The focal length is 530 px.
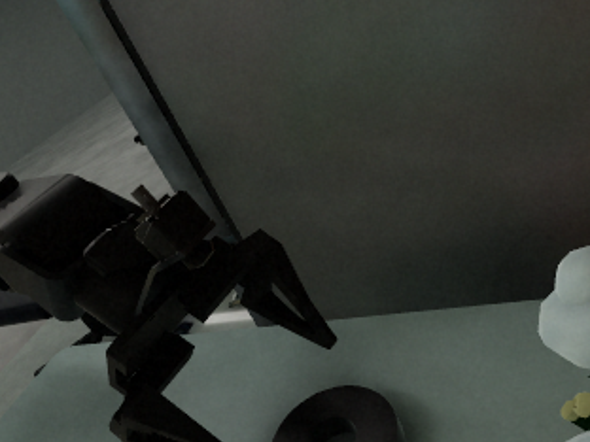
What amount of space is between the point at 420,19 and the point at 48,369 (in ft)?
1.756

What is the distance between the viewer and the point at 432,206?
68.7 cm

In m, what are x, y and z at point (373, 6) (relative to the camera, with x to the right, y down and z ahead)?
(0.080, -0.211, 0.585)

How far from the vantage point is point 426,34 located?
585 millimetres

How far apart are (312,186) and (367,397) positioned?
439mm

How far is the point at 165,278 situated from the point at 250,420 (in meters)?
0.132

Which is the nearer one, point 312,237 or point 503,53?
point 503,53

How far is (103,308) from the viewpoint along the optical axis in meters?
0.308

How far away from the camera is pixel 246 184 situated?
74.8 centimetres

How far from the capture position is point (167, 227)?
24.4 cm

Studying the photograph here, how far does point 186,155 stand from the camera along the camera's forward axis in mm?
748

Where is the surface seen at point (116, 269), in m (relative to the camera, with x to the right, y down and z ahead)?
(-0.102, 0.030, 0.300)

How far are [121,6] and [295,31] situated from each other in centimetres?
20.9

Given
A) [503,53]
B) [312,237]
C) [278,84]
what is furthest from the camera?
[312,237]

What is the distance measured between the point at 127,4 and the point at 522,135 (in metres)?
0.471

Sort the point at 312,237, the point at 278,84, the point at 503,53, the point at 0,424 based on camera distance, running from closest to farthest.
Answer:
the point at 0,424 → the point at 503,53 → the point at 278,84 → the point at 312,237

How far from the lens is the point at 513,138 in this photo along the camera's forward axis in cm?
61.4

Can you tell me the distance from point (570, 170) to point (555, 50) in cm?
13.6

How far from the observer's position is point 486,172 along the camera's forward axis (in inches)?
25.30

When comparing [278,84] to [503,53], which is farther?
[278,84]

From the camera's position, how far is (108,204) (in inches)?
13.23

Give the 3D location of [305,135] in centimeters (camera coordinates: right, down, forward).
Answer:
(1.2, -9.9, 68.3)
